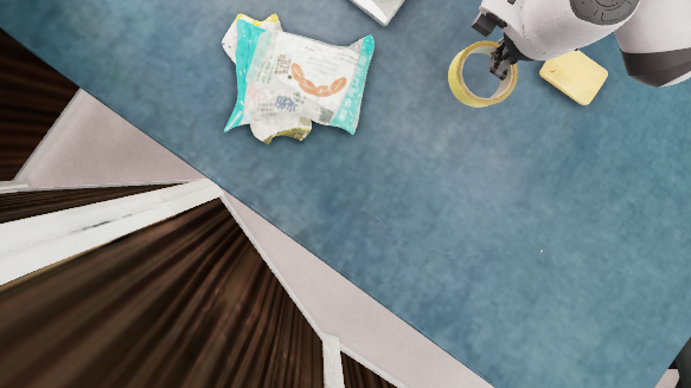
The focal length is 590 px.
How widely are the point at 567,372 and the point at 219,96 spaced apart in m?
0.82

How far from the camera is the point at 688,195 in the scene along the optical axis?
109.5cm

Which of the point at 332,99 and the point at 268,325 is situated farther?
the point at 268,325

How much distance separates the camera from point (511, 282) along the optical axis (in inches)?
42.76

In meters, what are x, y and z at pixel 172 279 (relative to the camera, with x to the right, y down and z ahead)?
(-0.268, 0.133, 0.932)

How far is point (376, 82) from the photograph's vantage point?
3.426 feet

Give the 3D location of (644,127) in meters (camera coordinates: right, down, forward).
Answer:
(0.567, -0.127, 1.081)

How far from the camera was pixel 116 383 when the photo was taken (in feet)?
1.98

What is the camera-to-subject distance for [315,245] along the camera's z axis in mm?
1059

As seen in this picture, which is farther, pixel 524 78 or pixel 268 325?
pixel 268 325

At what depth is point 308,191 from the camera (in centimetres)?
105.1

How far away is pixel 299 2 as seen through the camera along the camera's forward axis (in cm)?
102.6

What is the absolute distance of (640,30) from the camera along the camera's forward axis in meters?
0.64

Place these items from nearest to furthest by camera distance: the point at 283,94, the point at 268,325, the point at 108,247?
1. the point at 108,247
2. the point at 283,94
3. the point at 268,325

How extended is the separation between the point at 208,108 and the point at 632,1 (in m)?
0.70

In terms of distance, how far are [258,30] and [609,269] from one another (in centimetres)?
78.3

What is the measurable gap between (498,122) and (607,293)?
39.1 centimetres
